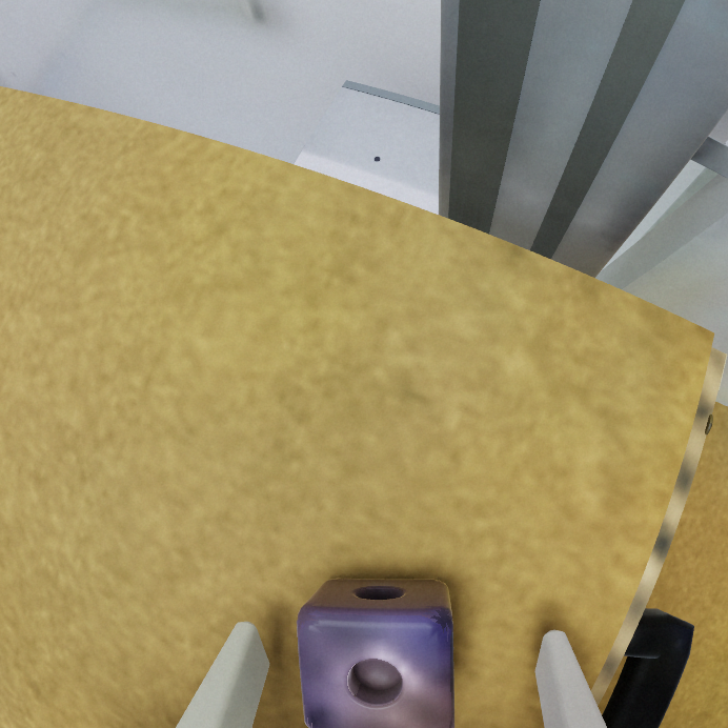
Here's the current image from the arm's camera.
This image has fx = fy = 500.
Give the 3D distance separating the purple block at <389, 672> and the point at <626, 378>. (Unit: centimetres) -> Around 10.3 centimetres.
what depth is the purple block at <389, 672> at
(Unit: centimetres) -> Around 10.2 centimetres.
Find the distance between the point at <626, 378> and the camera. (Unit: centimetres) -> Around 13.1 centimetres.
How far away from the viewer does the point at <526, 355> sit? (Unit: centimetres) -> Around 13.6 centimetres.
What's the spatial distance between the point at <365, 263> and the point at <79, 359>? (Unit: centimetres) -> Around 10.4 centimetres.
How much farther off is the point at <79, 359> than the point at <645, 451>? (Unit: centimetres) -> Around 2.9 centimetres.
